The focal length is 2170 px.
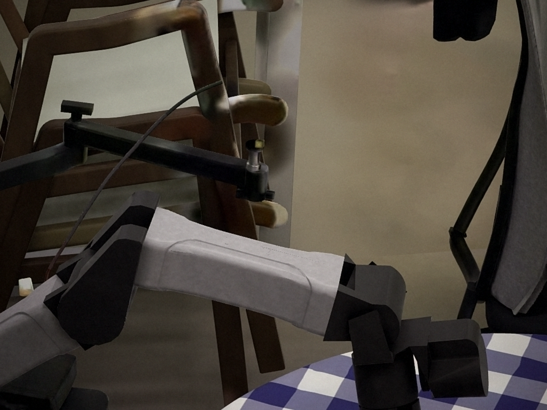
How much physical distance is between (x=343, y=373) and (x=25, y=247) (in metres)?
0.983

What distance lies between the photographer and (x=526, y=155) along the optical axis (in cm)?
293.5

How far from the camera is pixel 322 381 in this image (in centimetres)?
246.7

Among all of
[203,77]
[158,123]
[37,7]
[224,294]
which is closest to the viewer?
[224,294]

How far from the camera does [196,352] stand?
3841mm

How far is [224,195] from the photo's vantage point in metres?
3.306

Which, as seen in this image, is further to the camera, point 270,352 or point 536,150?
point 270,352

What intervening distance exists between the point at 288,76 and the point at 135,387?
2.031 ft

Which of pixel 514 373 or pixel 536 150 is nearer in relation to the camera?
pixel 514 373

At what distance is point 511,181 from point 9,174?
32.42 inches

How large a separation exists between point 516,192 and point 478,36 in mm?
264

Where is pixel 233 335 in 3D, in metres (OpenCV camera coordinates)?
(-0.064, 0.207, 3.443)

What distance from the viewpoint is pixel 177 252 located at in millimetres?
1946

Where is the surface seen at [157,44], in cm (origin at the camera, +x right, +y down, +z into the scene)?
(-19.3, -26.8, 360.5)

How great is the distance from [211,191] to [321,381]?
2.888 feet

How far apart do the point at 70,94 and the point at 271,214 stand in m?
0.410

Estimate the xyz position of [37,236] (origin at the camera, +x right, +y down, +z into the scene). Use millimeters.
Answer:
(-368, 49, 3377)

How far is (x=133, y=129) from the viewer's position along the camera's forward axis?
3244 millimetres

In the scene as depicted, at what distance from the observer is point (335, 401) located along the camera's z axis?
2.435 metres

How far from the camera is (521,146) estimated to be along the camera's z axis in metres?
2.943

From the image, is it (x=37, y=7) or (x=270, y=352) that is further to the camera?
(x=37, y=7)

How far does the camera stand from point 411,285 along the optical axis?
13.346 feet

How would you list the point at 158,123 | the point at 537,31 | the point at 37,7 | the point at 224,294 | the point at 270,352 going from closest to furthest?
the point at 224,294 → the point at 158,123 → the point at 537,31 → the point at 270,352 → the point at 37,7
